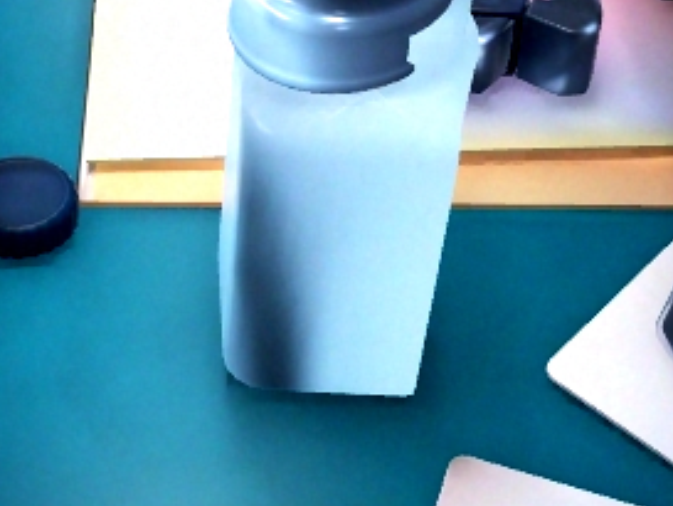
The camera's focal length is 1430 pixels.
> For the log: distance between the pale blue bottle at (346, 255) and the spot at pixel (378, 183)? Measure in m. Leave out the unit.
0.022
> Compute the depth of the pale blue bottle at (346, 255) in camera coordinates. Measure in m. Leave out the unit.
0.316
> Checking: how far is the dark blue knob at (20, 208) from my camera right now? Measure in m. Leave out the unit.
0.375
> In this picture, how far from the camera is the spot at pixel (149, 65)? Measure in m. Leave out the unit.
0.430
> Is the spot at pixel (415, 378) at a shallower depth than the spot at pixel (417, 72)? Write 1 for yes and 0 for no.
0
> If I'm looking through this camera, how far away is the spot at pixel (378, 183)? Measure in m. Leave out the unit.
0.302
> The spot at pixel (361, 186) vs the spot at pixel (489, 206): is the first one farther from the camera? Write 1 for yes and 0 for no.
0
